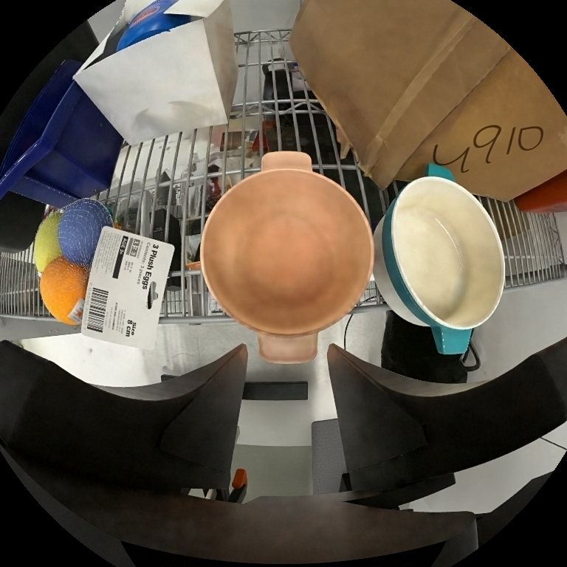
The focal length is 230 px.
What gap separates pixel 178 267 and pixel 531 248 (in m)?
1.08

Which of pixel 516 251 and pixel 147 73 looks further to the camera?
pixel 516 251

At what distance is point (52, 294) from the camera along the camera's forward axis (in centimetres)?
12.8

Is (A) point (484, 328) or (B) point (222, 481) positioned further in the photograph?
(A) point (484, 328)

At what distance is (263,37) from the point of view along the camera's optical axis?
1.741ft

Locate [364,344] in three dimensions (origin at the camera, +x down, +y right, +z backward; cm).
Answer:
(26.1, 34.7, -90.8)

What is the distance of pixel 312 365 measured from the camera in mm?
902

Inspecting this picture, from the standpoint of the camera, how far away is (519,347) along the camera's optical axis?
14.42 inches

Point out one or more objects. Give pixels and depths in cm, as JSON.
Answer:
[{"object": "white cardboard box", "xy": [150, 85], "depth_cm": 13.0}, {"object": "white bowl", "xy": [447, 261], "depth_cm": 19.1}, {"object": "toy", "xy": [122, 266], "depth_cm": 16.8}, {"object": "peach bowl", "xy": [308, 241], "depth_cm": 19.7}]

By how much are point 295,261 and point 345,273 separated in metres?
0.04

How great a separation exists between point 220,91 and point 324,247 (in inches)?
7.64

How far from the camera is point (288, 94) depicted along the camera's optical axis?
1.879 feet

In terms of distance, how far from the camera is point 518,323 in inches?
14.80

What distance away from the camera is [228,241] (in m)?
0.18

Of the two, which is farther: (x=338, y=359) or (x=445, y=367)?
(x=445, y=367)

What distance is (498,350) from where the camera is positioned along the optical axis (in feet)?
1.48

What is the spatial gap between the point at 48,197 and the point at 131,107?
153 millimetres

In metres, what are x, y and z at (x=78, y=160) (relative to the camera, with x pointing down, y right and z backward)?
(-0.125, -0.208, -0.138)
